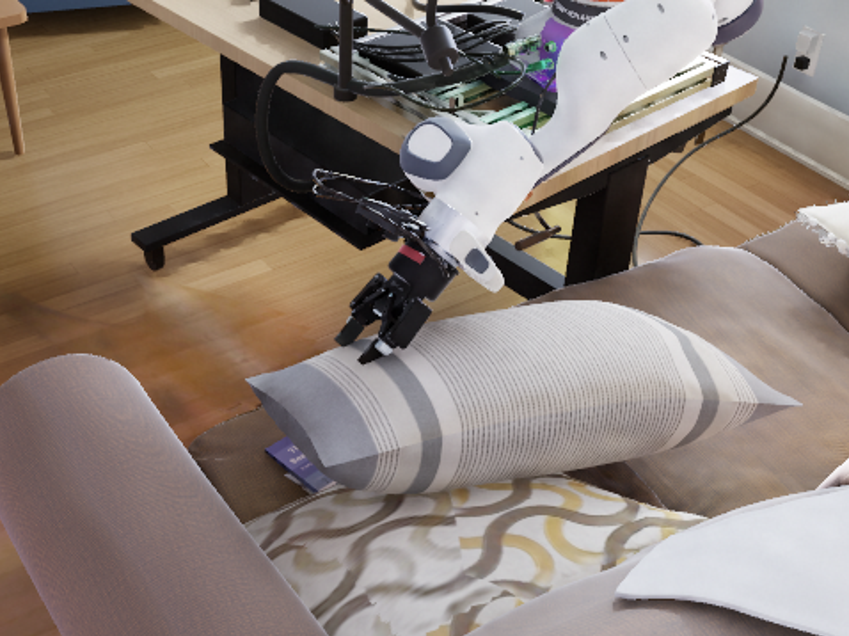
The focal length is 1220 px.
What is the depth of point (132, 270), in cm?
291.1
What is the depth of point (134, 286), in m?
2.858
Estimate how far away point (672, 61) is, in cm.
143.2
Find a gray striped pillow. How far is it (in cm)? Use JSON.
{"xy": [608, 356], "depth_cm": 144.8}
